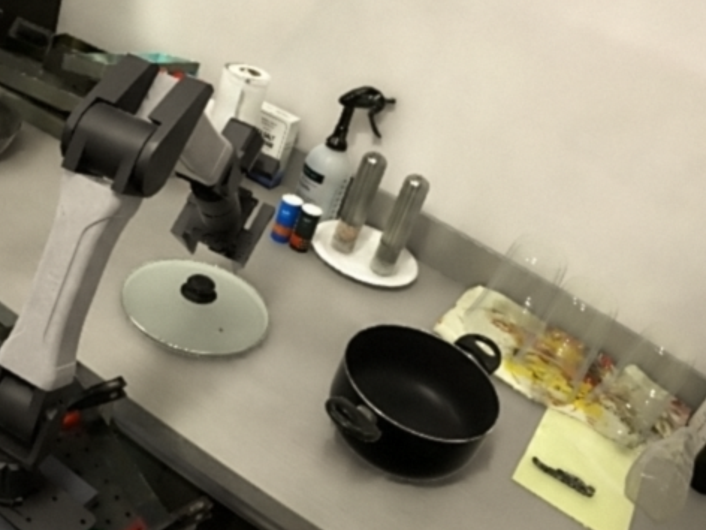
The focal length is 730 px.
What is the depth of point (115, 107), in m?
0.637
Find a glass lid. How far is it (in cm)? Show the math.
Location: (192, 327)
Edges: (121, 290), (269, 327)
Span in pixels = sqrt((269 - 121)**2 + (327 - 290)**2) = 153 px
Actual span ~ 24.2 cm
Depth = focal length * actual span / span in pixels = 730 * 24.2 / 153 = 115.5 cm
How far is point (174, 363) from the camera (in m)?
1.059
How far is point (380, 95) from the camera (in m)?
1.404
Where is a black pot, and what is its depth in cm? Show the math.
Location: (385, 382)
Edges: (329, 393), (499, 413)
Span in pixels = sqrt((499 - 329)**2 + (413 - 393)**2) = 171 px
Actual span ~ 25.3 cm
Depth = focal length * actual span / span in pixels = 730 * 25.3 / 171 = 108.0 cm
